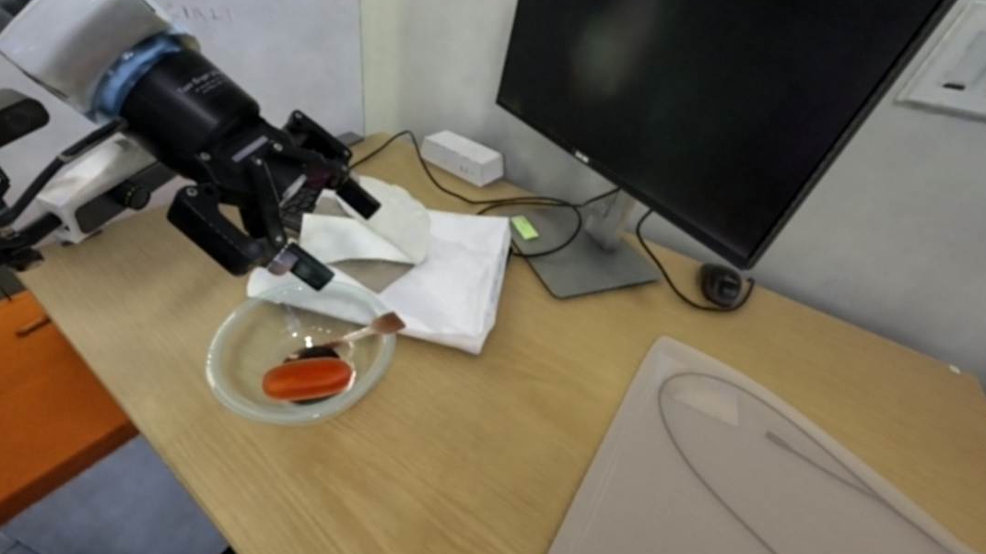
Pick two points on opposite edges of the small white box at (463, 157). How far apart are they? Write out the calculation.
Real size: about 20.4 cm
Endpoints: (422, 139), (504, 176)
Size in pixels = sqrt((504 - 422)^2 + (176 - 139)^2) = 90 px
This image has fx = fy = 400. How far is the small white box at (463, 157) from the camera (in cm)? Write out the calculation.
Distance = focal length * real size / size in pixels = 400 * 20.4 / 90 = 90.7 cm
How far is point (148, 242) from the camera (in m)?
0.61
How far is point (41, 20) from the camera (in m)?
0.18
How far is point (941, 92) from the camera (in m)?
0.51
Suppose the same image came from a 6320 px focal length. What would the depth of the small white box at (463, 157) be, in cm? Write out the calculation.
Distance = focal length * real size / size in pixels = 6320 * 20.4 / 90 = 1432.5 cm
